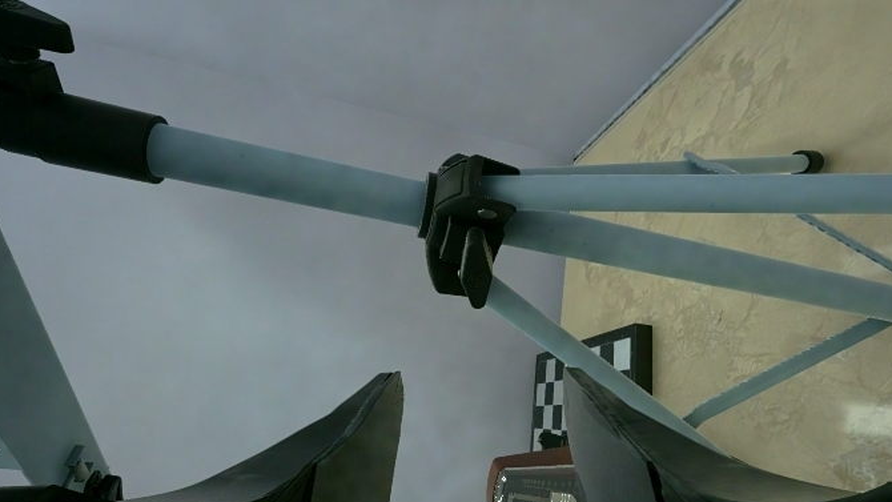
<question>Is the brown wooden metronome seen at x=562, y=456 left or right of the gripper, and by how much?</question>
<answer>2.6 in right</answer>
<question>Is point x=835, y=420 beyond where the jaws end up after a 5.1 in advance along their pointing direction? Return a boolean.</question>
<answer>false</answer>
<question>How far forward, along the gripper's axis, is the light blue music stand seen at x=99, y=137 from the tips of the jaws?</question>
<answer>2.6 in</answer>
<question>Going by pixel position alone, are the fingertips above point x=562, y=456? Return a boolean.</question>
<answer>true</answer>
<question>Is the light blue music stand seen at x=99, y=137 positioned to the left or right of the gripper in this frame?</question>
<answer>left</answer>
